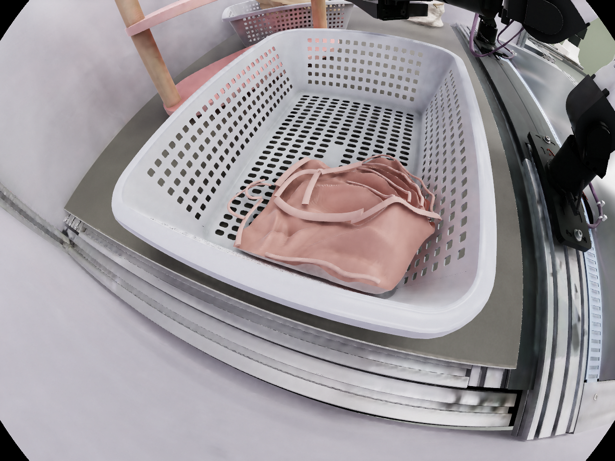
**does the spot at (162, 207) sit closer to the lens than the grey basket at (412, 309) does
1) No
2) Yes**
1

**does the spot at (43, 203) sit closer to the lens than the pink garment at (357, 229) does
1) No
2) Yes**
1

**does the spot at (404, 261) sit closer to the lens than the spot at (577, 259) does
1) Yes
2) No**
1

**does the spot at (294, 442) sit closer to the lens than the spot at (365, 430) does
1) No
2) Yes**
2

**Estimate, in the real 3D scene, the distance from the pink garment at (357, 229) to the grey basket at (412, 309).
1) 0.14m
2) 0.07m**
2

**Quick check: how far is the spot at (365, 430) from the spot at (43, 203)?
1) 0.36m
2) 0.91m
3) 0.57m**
3

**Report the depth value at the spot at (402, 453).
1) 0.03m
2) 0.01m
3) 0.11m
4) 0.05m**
3

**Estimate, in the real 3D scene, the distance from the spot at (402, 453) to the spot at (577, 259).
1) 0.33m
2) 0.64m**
1

